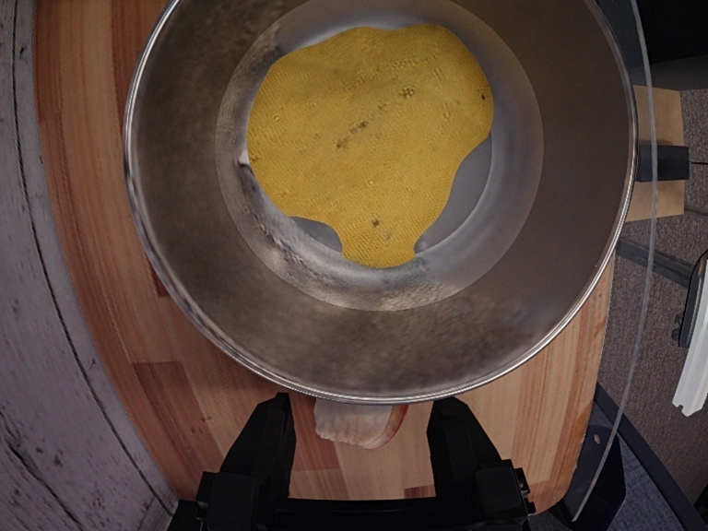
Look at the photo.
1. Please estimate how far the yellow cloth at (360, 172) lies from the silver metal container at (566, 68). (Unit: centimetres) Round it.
7
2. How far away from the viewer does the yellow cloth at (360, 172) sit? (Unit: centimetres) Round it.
11
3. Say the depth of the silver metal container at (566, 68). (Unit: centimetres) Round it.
7
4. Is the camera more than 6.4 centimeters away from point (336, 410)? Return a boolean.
True
